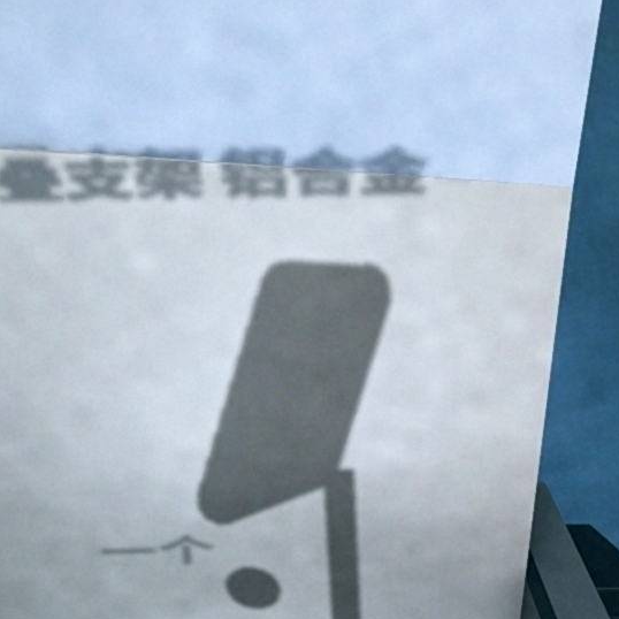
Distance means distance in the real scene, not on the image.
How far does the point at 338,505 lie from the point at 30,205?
40 mm

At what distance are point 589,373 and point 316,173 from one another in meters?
0.153

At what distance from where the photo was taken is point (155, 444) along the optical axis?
0.235 feet

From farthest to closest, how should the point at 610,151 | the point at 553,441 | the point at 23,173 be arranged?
the point at 553,441, the point at 610,151, the point at 23,173

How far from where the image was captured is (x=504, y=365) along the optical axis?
69 mm

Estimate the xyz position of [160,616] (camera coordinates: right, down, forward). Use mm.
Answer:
(-15, 32, 80)

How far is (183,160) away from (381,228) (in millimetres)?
17

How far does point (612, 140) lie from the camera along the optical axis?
17.0 centimetres

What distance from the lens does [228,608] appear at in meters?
0.080

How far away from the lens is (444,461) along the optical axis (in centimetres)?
7.3

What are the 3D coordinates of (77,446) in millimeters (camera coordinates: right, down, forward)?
(-22, 13, 71)

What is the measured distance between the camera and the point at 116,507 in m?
0.074

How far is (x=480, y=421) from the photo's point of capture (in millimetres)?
71

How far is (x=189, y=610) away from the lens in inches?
3.14

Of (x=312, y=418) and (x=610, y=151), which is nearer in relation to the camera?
(x=312, y=418)

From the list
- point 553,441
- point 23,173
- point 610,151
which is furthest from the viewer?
point 553,441

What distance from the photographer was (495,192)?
0.205 feet

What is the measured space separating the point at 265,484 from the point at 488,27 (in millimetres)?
45

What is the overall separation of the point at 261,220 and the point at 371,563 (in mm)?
37

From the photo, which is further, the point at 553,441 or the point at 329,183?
the point at 553,441

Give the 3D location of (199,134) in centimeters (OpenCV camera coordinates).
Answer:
(-0.9, -1.4, 6.1)

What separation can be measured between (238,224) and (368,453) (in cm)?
2.5
